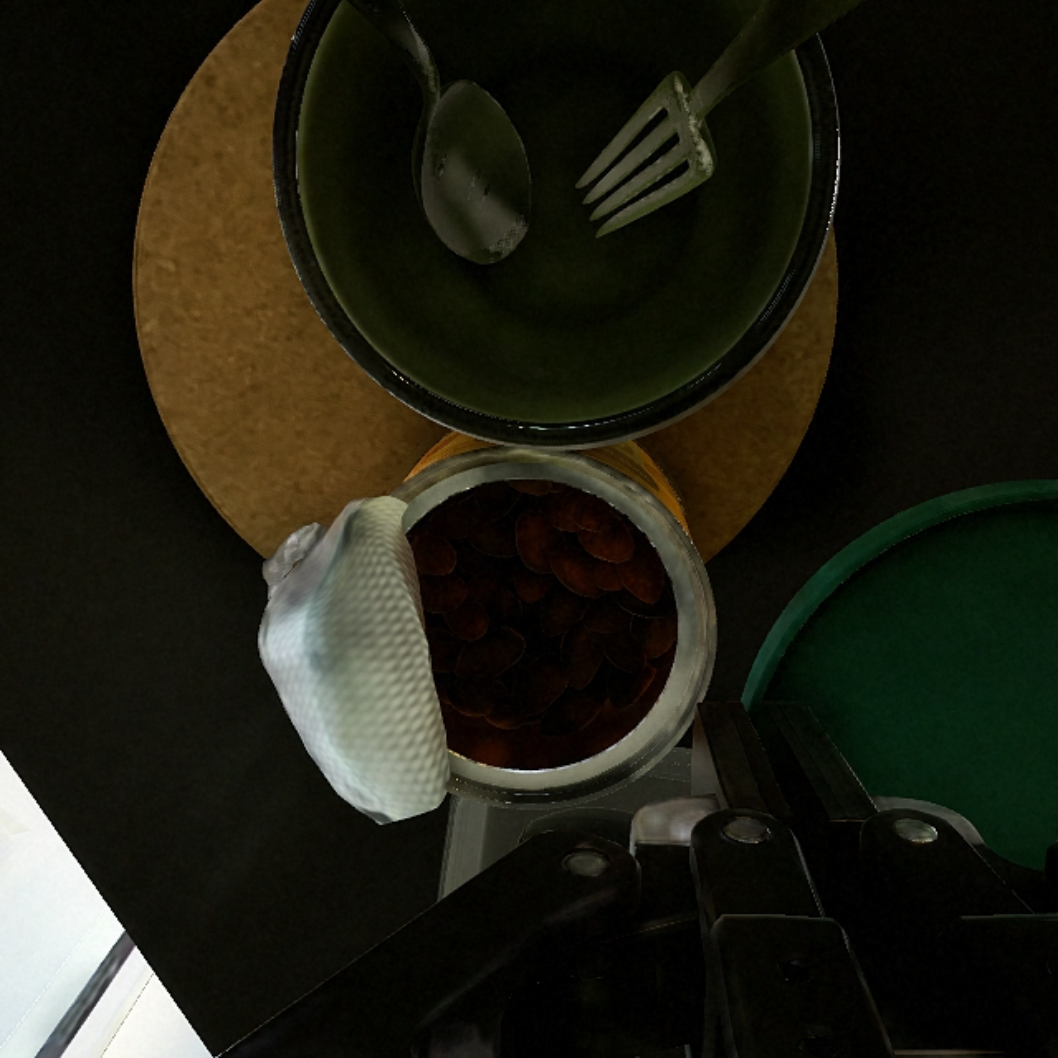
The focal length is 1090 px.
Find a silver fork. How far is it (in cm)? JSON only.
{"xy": [772, 17], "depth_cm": 16.0}
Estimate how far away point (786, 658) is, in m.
0.166
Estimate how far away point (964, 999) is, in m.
0.096
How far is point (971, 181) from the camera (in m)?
0.277
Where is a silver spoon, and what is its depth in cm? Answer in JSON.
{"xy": [486, 189], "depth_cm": 26.1}
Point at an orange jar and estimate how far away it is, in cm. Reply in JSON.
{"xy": [357, 584], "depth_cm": 23.4}
